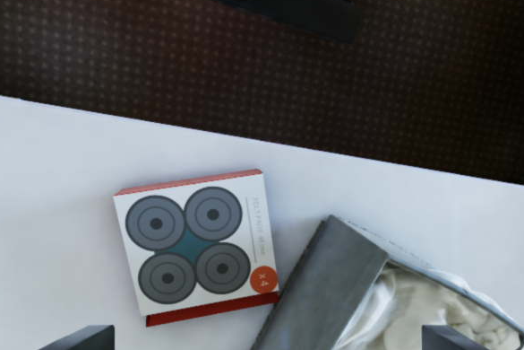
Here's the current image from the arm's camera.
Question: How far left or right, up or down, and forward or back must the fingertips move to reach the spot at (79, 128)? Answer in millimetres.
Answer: 166 left, 121 up and 225 forward

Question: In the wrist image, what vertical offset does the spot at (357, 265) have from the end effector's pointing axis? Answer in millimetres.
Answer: 9 up

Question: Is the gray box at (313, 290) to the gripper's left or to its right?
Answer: right

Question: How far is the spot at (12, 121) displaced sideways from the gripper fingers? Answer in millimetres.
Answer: 217 left

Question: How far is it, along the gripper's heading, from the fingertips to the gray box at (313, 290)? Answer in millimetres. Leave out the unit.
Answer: 223

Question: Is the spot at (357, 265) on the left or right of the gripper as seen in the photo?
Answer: right

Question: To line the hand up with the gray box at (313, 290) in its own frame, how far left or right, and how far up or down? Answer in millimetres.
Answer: 35 right and 17 down

